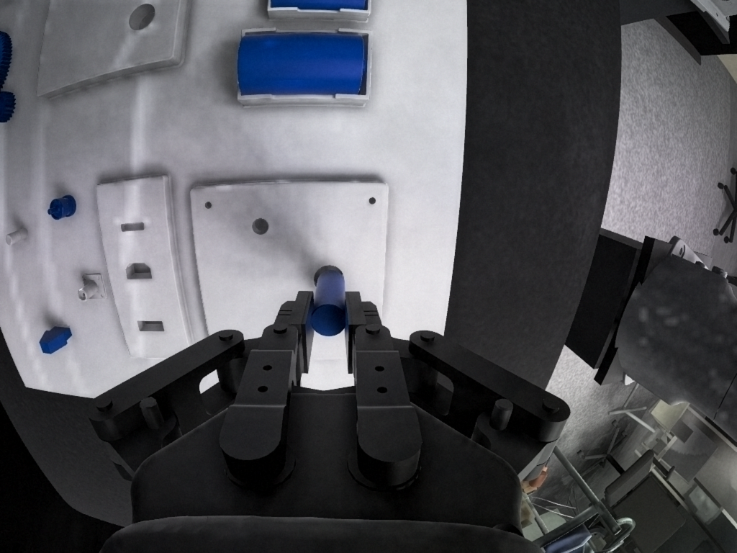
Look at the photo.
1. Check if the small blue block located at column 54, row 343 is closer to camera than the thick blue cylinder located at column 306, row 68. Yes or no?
no
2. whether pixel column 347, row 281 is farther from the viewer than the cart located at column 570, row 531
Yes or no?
no
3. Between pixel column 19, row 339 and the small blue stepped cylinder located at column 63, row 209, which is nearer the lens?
the small blue stepped cylinder located at column 63, row 209
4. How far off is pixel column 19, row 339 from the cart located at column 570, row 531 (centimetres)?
approximately 128.2 centimetres
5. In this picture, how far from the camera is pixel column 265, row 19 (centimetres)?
approximately 13.8 centimetres
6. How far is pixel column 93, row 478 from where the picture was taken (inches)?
approximately 9.3 inches
